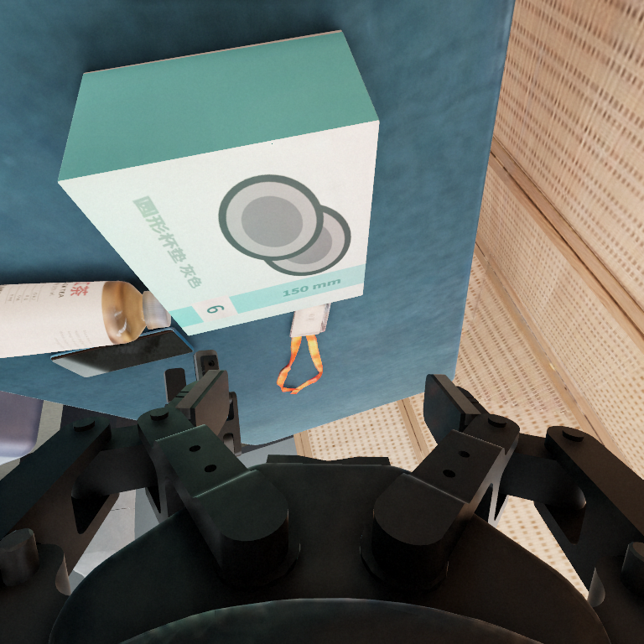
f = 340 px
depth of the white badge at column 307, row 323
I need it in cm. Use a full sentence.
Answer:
The z-distance from the camera to the white badge is 52.3 cm.
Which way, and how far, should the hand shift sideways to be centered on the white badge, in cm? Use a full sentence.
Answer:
Laterally, the white badge lies away from the gripper tips by 2.8 cm left.
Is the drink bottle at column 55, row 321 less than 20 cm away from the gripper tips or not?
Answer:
Nope
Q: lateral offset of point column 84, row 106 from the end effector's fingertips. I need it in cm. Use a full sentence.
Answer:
For the fingers to line up with point column 84, row 106, the hand should shift 13.6 cm left.
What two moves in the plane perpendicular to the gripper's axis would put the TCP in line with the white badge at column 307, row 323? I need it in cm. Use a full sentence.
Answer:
Aligning the claw with the white badge at column 307, row 323 in the gripper's own frame takes 2.8 cm left and 5.8 cm down.
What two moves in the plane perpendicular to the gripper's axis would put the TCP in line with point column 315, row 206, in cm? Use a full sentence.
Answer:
For the TCP to aim directly at point column 315, row 206, the required in-plane correction is 0.7 cm left and 8.6 cm up.
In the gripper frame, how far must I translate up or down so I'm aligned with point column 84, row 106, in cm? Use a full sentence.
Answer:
For the arm to point straight at point column 84, row 106, its up/down shift in the gripper's own frame is 13.8 cm up.
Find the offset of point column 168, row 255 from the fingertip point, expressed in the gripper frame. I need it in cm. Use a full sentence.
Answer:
In gripper coordinates, the offset from the fingertips to point column 168, row 255 is 10.1 cm left, 5.6 cm up and 7.8 cm forward.
